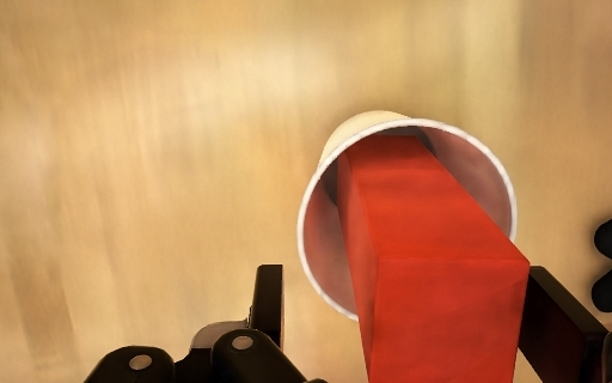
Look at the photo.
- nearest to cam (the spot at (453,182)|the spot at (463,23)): the spot at (453,182)
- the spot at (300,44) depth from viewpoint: 10.9 inches
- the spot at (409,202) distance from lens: 7.2 inches
